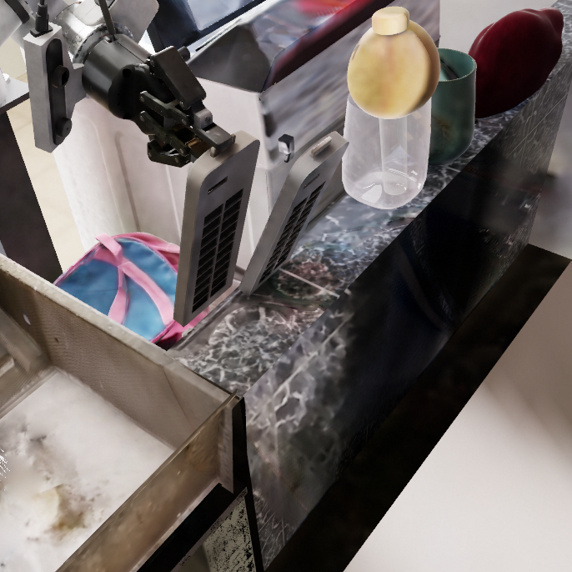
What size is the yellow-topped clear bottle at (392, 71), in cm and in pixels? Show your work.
True size ≈ 12.3 cm
Opposite edges: (347, 80), (440, 62)
Size in the image = √((440 − 347)² + (80 − 62)²) = 95 px
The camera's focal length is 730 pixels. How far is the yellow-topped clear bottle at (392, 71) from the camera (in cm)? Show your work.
Distance from the camera = focal length × true size ÷ size in the image = 730 × 12.3 ÷ 95 = 94.5 cm
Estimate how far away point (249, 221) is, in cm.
138.7
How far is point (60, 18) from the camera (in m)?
0.757
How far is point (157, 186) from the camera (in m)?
1.527
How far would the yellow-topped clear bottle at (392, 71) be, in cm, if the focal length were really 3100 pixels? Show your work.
Distance from the camera = focal length × true size ÷ size in the image = 3100 × 12.3 ÷ 95 = 401.4 cm
